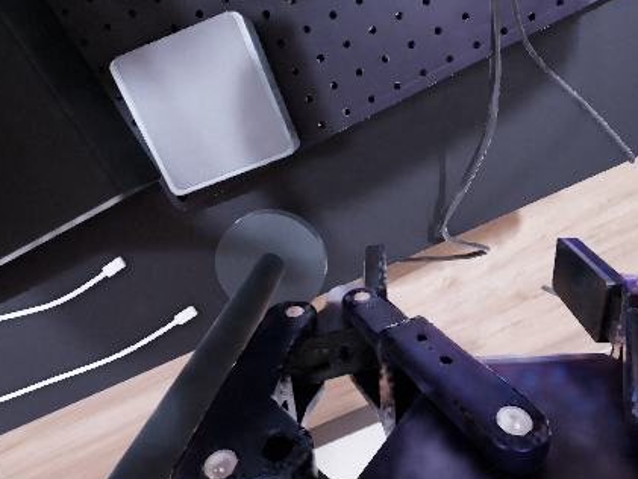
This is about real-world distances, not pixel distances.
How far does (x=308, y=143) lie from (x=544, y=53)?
0.23 meters

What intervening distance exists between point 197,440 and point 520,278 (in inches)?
49.85

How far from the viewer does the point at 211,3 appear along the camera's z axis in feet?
1.23

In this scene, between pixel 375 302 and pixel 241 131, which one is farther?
pixel 241 131

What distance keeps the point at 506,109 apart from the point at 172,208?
1.115 feet

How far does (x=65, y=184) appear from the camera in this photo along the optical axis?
359 mm

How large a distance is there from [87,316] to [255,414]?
48.0 centimetres

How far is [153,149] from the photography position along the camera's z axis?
1.251 ft

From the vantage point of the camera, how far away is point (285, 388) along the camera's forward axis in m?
0.10

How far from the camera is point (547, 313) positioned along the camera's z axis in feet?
3.98

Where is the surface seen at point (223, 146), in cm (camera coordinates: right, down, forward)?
(-7.9, -7.9, 37.4)

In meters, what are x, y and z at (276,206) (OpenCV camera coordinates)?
(-0.041, -0.033, 0.440)

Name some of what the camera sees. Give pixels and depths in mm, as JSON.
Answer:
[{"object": "small computer", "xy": [223, 117], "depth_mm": 367}]

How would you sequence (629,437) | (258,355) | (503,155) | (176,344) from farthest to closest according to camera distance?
1. (176,344)
2. (503,155)
3. (258,355)
4. (629,437)

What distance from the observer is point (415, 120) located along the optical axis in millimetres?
400

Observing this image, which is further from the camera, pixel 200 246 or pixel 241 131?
pixel 200 246

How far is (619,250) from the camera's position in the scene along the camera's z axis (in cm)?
113.7

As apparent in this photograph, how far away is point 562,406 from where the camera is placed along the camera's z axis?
0.08 metres
